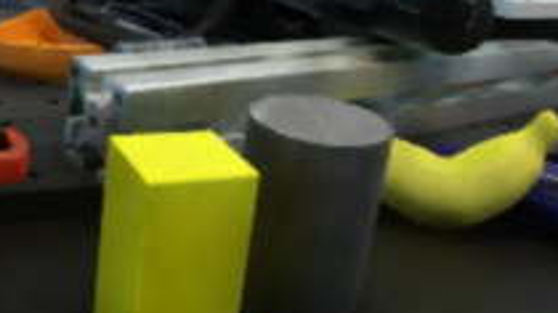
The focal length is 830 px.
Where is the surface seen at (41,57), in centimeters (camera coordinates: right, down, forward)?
(-10.9, -4.6, 38.6)

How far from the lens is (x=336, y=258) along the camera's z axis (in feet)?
0.80

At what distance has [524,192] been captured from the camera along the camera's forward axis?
32.6 cm

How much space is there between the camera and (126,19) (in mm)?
429

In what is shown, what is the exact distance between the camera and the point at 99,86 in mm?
306

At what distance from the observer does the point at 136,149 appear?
0.21 meters

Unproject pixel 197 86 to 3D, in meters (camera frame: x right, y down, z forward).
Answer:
(-0.029, -0.025, 0.299)

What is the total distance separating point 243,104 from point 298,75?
0.03 meters

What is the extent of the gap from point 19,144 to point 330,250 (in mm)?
125

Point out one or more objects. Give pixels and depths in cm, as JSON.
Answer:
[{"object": "yellow block", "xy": [147, 242], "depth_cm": 20.0}, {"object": "yellow banana", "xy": [426, 173], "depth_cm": 32.4}]

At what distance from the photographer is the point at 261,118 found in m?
0.24

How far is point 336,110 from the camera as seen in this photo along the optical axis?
0.854ft

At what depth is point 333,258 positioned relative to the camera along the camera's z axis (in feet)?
0.80
